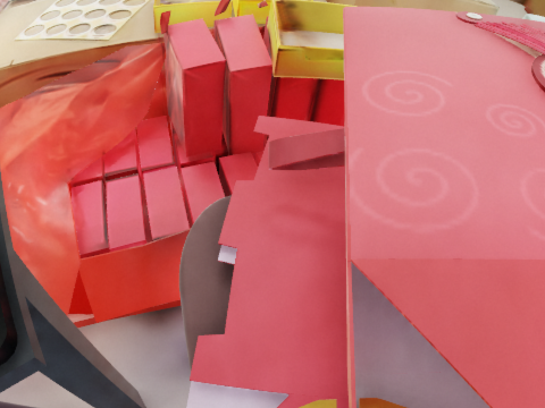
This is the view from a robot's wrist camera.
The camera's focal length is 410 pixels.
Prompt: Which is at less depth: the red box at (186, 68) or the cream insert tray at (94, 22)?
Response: the red box

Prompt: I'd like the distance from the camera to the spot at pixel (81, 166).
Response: 22.9in

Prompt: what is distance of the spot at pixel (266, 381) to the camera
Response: 5.4in

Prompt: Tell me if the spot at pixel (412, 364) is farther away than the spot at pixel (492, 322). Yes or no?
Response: yes

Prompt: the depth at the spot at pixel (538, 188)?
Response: 2.8in

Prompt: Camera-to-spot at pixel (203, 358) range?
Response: 5.6in

